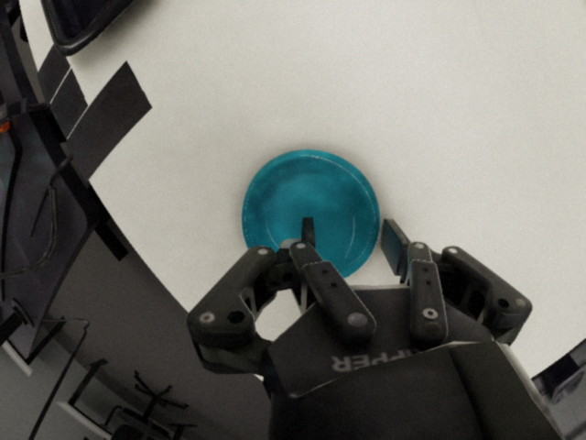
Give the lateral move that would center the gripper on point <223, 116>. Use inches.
Should be 3.3 in left.
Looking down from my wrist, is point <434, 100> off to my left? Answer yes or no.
no
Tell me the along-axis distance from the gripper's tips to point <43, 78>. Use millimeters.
I'd say 29 mm.
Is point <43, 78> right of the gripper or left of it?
Left, as far as I can tell.
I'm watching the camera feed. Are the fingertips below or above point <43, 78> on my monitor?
The fingertips appear below point <43, 78> in the picture.
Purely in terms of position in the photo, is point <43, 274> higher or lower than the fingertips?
Point <43, 274> is lower in the photo.
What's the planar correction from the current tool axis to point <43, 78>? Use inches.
The gripper should go 11.8 in left and 5.9 in up.
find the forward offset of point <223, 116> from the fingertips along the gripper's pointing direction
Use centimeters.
Still 1.5 cm.
